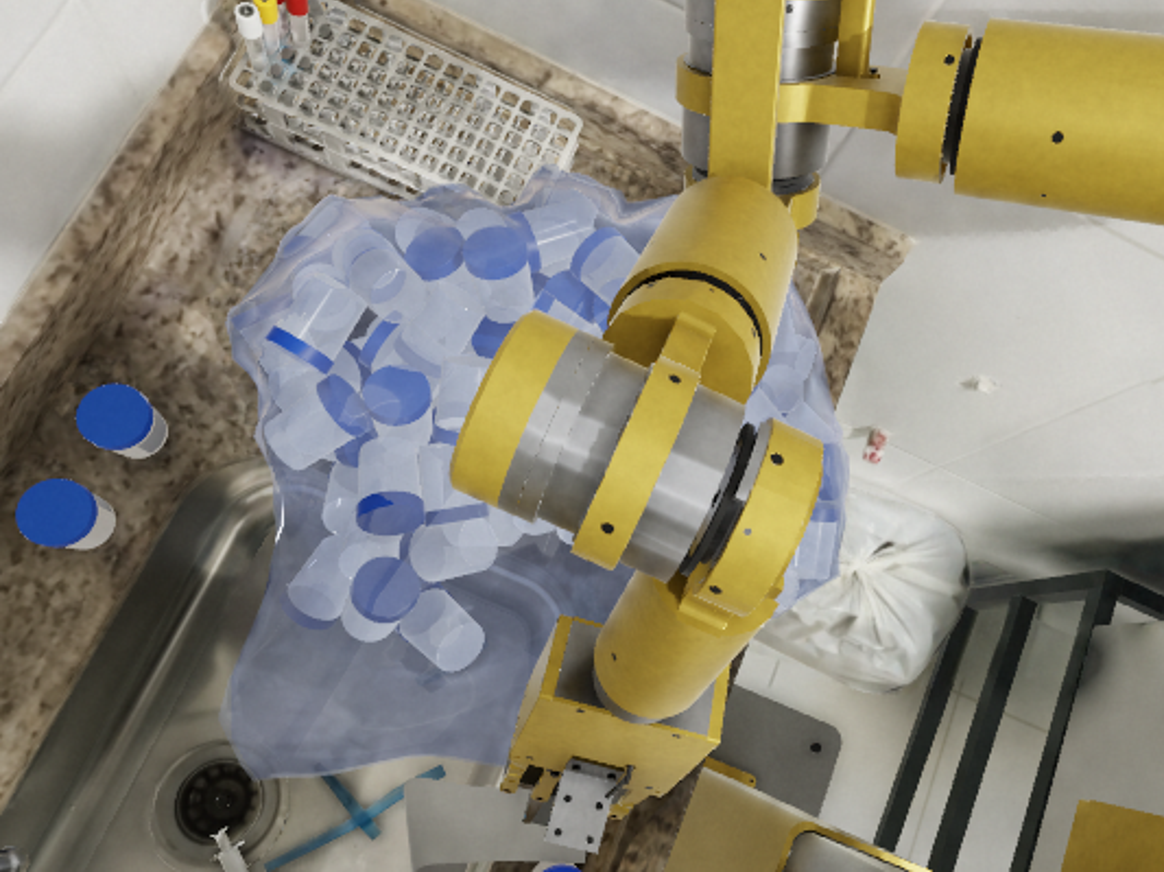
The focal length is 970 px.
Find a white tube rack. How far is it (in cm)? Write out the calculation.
Pixel: (330, 127)
Endpoints: (371, 184), (436, 48)
Apparent size = √((436 − 371)² + (184 − 48)²) = 151 px
Real size ≈ 12.2 cm
Depth = focal length × real size ÷ apparent size = 970 × 12.2 ÷ 151 = 78.4 cm
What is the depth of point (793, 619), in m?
1.39
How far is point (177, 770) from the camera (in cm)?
82.6
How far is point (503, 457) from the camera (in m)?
0.28
